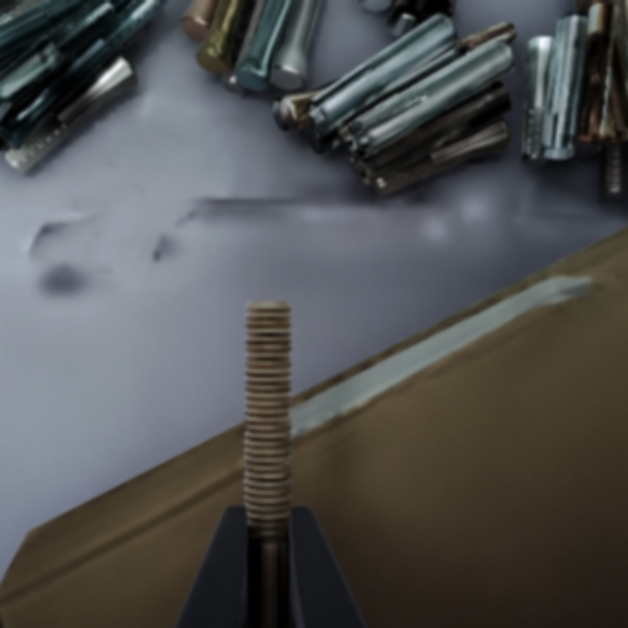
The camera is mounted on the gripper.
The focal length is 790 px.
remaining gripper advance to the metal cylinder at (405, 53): 0.140 meters
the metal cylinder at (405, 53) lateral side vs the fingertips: right
